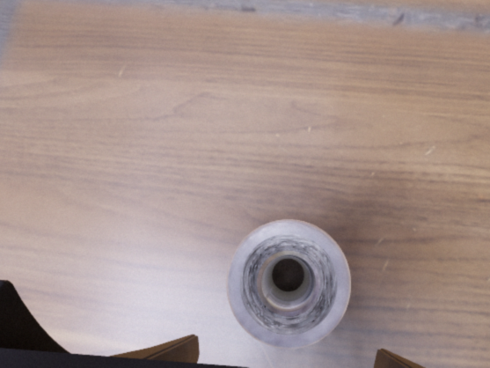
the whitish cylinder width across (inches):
1.9
